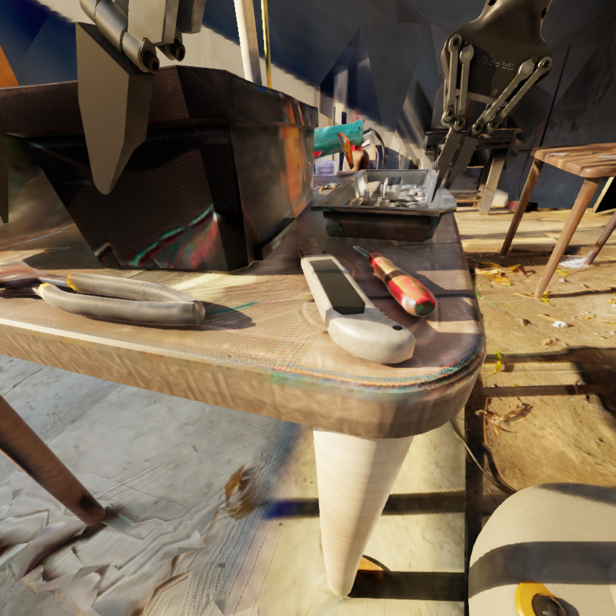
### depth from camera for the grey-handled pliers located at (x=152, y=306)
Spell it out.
Fifteen centimetres

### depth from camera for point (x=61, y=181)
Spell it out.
Twenty-one centimetres

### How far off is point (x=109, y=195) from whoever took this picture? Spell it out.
Twenty-one centimetres

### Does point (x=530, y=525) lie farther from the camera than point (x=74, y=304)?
Yes

